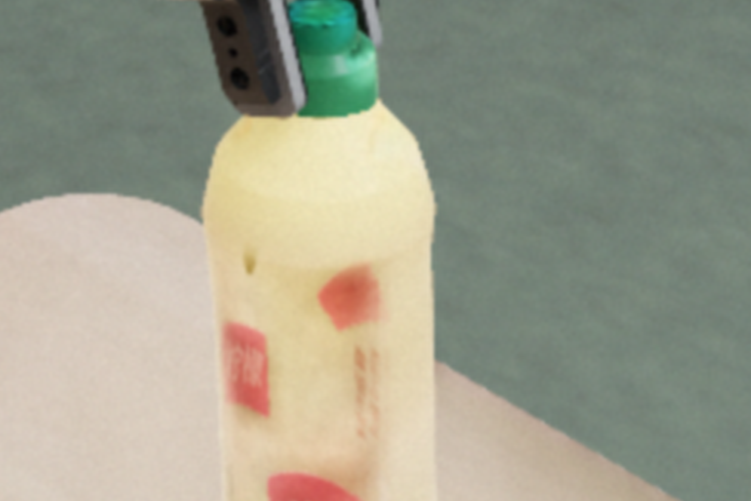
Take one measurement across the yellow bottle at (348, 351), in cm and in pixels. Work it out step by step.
Real size ≈ 6.2 cm
Endpoints: (215, 353), (433, 351)
Size in the image = √((433 - 215)² + (353 - 351)²) = 218 px
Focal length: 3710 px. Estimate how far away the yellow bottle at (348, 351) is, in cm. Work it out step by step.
Distance from the camera = focal length × real size / size in the image = 3710 × 6.2 / 218 = 105.5 cm
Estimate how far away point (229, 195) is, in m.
1.027
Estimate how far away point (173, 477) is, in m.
1.258
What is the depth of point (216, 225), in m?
1.032
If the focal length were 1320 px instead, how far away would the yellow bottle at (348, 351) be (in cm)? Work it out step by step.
Distance from the camera = focal length × real size / size in the image = 1320 × 6.2 / 218 = 37.5 cm
